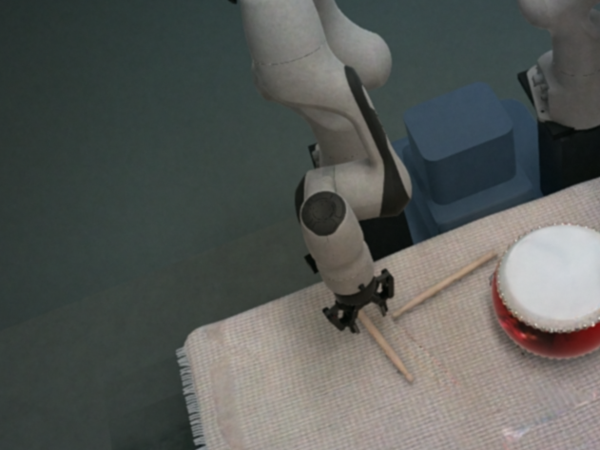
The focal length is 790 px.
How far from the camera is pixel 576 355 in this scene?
1.32 m

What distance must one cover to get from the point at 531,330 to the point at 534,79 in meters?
0.62

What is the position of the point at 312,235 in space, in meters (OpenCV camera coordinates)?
(0.019, 0.015, 1.175)

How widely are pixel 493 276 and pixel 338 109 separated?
44.4 centimetres

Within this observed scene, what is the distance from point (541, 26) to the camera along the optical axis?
4.568 ft

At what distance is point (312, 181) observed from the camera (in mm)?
1251

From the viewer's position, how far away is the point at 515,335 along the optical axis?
133.0cm

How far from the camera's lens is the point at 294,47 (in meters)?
1.09

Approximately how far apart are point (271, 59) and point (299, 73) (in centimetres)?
4.3

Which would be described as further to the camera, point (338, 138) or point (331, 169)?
point (338, 138)

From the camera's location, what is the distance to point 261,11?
42.38 inches

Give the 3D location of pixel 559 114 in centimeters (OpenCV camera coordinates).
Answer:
(54.3, -23.1, 162.3)

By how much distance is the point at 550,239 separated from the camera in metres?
1.35

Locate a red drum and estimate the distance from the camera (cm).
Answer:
[534,294], 130.0 cm

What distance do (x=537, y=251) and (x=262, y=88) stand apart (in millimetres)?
567

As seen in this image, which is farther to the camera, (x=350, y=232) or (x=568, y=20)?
(x=568, y=20)

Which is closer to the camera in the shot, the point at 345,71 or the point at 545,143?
the point at 345,71

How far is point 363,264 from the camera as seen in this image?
4.098 ft

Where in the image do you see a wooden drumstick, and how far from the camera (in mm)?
(466,269), 1498 mm
